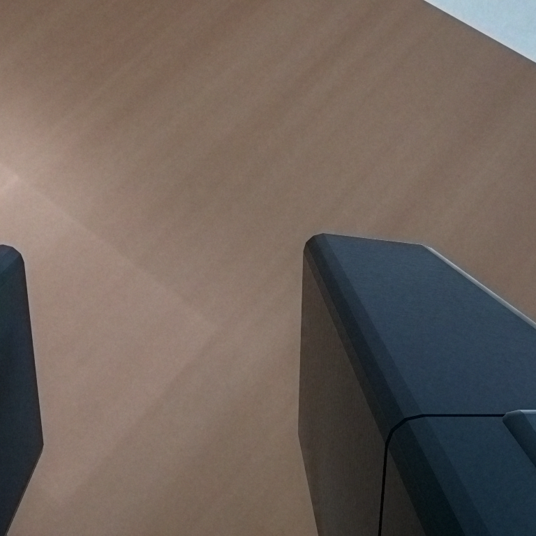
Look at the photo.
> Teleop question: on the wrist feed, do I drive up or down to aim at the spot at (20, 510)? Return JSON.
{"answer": "down"}
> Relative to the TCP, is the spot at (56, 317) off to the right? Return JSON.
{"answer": false}
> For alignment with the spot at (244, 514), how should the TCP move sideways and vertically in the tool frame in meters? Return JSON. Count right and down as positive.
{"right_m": 0.008, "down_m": 0.061}
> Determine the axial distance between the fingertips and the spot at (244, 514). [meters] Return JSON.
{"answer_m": 0.056}
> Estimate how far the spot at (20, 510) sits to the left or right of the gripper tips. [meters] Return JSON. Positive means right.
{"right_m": -0.035}
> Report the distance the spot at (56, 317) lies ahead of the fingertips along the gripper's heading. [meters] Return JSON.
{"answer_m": 0.086}
